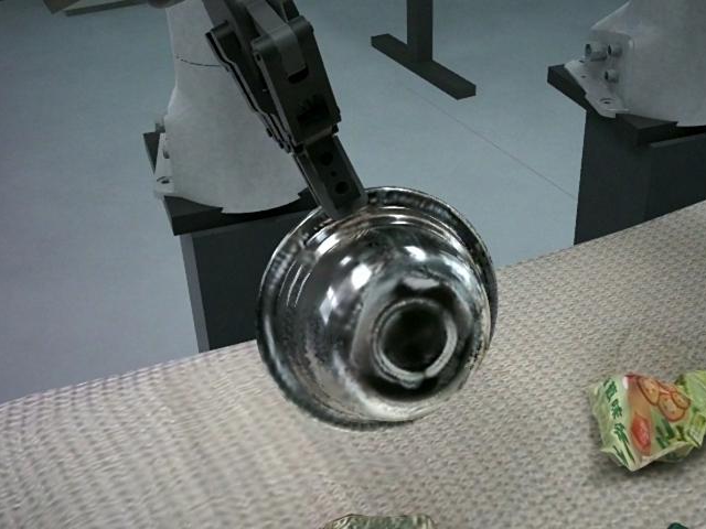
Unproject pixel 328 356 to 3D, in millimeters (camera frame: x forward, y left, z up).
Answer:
(437, 12, -43)

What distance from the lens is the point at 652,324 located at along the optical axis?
73.5 centimetres

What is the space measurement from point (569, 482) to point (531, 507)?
0.113 ft

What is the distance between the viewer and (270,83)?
400mm

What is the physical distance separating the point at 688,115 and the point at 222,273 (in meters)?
0.526

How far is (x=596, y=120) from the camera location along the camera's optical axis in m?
1.106

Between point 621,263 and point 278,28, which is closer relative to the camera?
point 278,28

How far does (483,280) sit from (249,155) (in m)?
0.423

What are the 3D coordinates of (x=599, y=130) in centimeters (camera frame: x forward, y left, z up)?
(110.4, -29.1, 15.8)

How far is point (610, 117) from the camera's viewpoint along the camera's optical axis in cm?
103.9

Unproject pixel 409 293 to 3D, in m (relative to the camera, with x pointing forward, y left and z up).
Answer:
(0.437, -0.026, -0.014)

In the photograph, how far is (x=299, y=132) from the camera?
1.384 ft

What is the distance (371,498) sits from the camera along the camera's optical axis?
595 millimetres

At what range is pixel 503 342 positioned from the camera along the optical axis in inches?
28.45

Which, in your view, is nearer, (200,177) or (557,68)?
(200,177)

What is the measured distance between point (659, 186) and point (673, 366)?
392 millimetres

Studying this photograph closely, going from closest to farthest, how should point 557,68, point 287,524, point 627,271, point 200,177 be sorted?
point 287,524
point 627,271
point 200,177
point 557,68

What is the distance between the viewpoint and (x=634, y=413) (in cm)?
61.3

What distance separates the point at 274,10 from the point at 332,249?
0.117 metres

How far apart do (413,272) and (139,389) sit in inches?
13.04

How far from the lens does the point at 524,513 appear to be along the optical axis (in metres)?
0.578

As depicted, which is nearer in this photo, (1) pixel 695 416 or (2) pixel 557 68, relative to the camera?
(1) pixel 695 416

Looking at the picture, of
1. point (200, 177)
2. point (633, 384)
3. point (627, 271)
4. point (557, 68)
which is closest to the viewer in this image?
point (633, 384)
